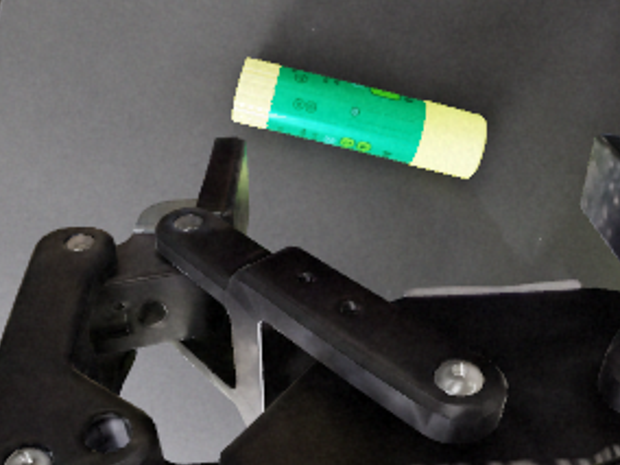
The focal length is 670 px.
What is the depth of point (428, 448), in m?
0.070
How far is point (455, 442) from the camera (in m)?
0.069
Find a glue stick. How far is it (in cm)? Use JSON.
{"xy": [380, 118], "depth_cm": 29.0}
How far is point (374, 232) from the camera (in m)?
0.323
